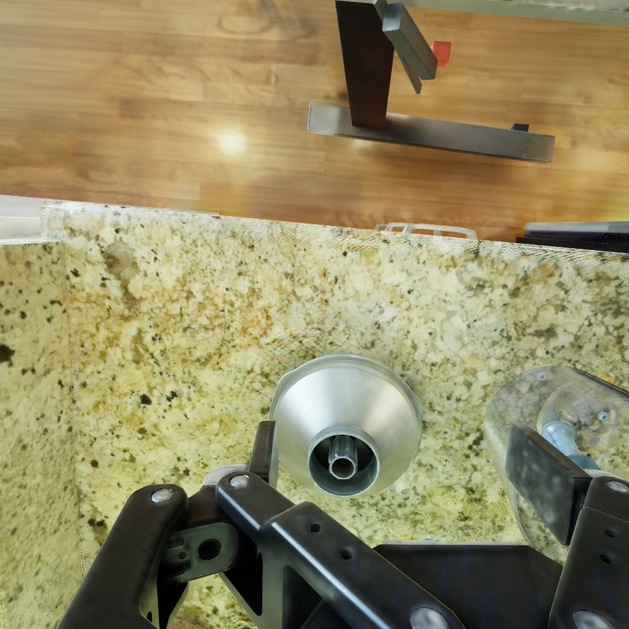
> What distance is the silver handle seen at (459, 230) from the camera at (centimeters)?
43.8 centimeters
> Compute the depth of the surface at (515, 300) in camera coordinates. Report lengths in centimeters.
35.0 centimeters
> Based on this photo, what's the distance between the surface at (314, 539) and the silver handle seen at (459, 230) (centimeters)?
41.6 centimeters
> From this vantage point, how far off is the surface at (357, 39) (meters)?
0.657 meters
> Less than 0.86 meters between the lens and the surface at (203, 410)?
Yep
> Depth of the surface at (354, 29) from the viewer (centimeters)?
62.7 centimeters
